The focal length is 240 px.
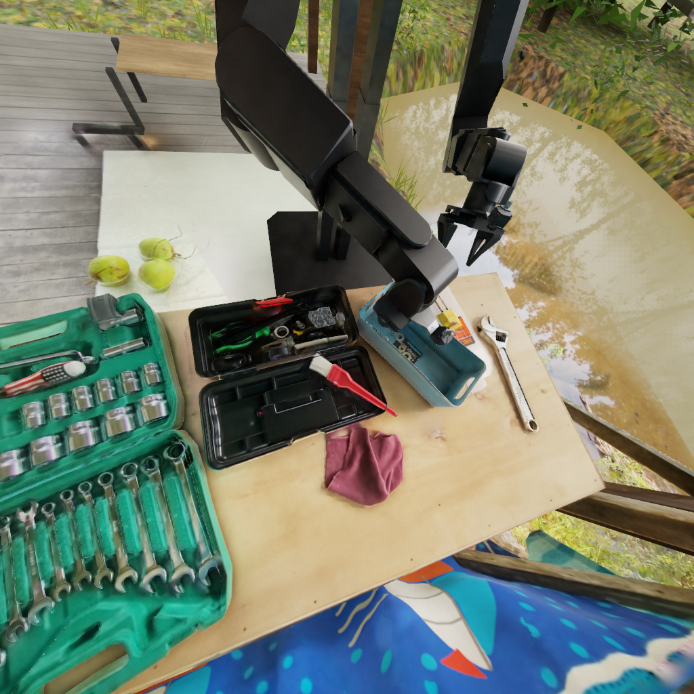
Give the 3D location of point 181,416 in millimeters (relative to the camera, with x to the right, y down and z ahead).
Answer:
(-301, 126, 429)

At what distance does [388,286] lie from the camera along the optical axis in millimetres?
527

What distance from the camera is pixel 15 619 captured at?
312mm

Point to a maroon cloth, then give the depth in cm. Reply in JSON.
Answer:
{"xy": [369, 476], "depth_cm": 44.4}

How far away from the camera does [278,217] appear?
1.27 m

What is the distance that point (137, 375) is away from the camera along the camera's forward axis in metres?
0.42

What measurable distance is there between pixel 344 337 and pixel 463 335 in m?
0.32

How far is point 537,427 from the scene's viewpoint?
21.30 inches

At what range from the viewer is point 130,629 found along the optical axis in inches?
12.70

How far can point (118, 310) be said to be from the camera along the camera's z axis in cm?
46.8

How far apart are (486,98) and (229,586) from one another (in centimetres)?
110.4

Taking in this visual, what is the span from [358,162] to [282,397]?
1.232ft

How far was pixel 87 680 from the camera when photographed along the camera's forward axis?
31.2cm

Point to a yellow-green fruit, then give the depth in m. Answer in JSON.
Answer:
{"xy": [167, 272], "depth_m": 1.182}

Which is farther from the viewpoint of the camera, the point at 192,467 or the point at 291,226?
the point at 291,226

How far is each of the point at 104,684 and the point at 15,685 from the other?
0.12 meters

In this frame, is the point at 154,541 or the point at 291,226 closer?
the point at 154,541

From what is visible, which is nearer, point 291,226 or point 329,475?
point 329,475

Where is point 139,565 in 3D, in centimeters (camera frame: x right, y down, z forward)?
(-31.6, 33.4, 36.0)
